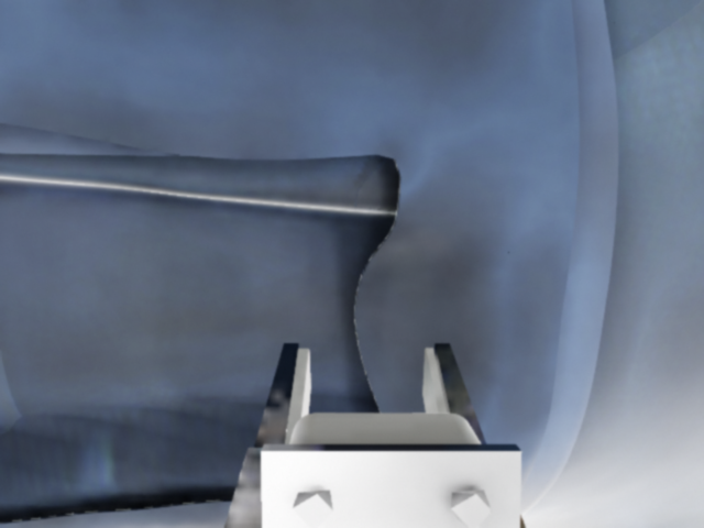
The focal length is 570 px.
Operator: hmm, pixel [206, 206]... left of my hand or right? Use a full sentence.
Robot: To center on pixel [206, 206], the arm must translate left.
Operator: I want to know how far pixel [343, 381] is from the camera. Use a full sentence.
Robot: Pixel [343, 381] is at a depth of 205 millimetres.
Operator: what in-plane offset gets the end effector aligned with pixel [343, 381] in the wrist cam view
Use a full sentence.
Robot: The planar move that aligns the end effector with pixel [343, 381] is 7 millimetres to the left and 32 millimetres down.
